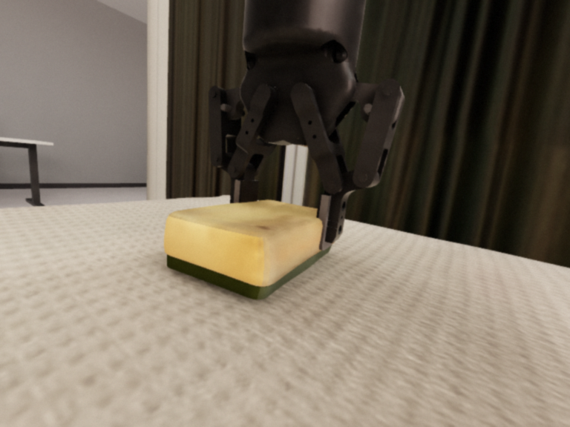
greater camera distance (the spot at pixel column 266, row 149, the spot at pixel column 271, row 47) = spot at pixel column 266, row 149
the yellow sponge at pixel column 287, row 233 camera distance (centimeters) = 14
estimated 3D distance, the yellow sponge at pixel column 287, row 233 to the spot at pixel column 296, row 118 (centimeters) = 8
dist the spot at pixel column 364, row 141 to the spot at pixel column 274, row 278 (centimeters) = 9
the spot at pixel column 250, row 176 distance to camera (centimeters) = 21
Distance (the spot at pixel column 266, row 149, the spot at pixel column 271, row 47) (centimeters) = 7
